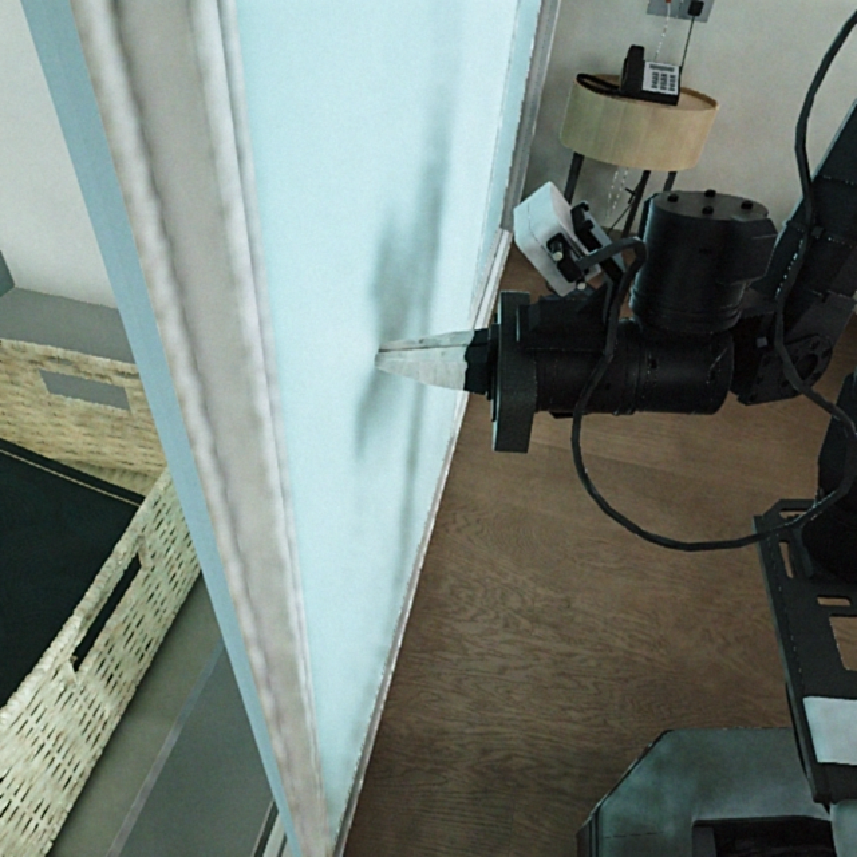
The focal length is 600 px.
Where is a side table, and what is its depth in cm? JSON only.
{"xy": [662, 142], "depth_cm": 165.6}
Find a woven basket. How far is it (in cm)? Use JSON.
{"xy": [30, 770], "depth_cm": 33.2}
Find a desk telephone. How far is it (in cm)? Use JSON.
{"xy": [662, 89], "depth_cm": 168.1}
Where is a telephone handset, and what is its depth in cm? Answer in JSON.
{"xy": [632, 86], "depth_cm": 165.4}
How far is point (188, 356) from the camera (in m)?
0.190
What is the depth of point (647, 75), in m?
1.714
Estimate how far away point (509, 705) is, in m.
0.968
